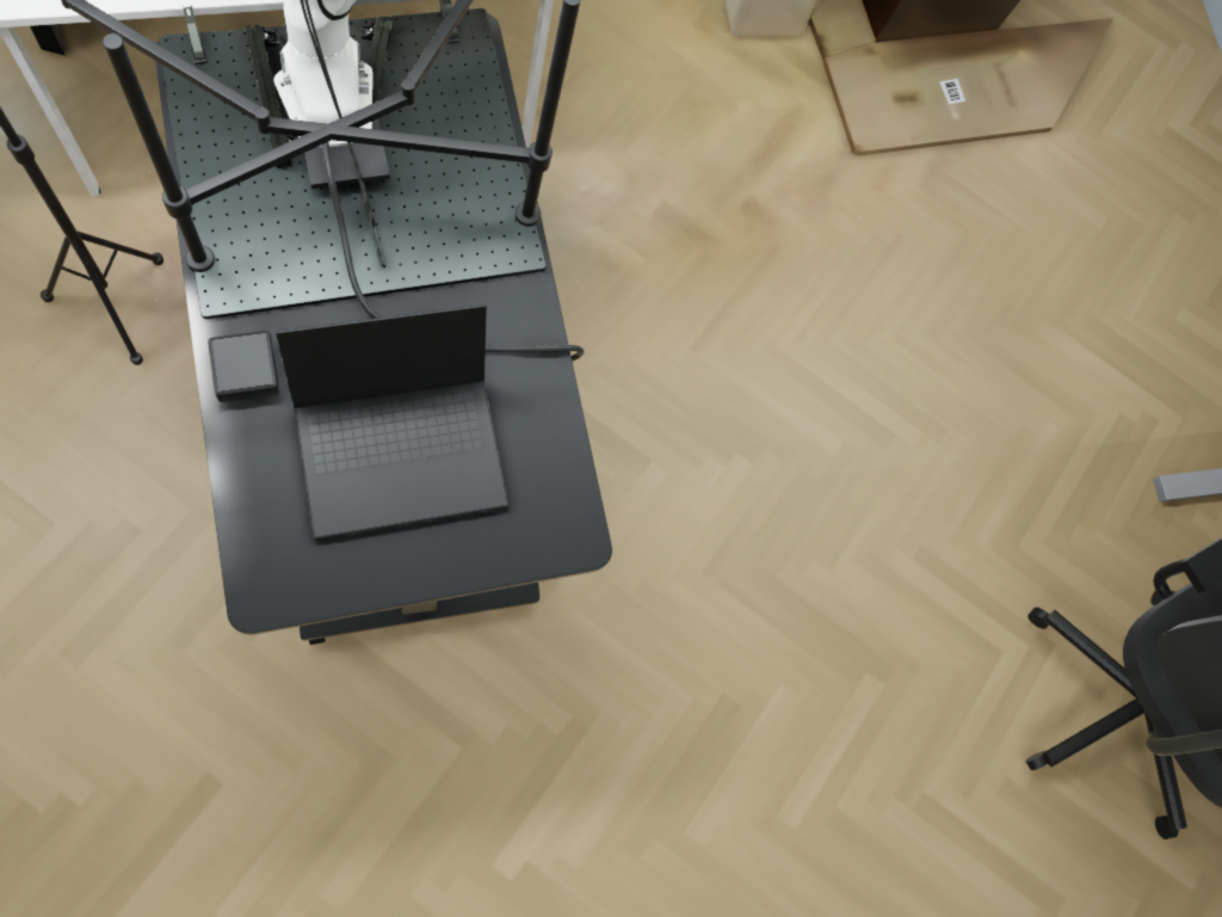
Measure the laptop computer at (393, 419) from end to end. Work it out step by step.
True size ≈ 38.0 cm
Edge pixels: (380, 317), (408, 525)
Size in pixels = √((408 - 380)² + (525 - 317)²) = 210 px
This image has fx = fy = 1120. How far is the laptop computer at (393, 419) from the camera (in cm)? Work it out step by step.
Depth = focal length × true size / size in pixels = 1120 × 38.0 / 210 = 202.7 cm
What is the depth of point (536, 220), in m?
2.217
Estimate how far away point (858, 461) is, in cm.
302.0
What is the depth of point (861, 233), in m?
3.237
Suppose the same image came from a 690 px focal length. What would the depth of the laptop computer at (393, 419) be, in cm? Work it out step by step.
Depth = focal length × true size / size in pixels = 690 × 38.0 / 210 = 124.9 cm
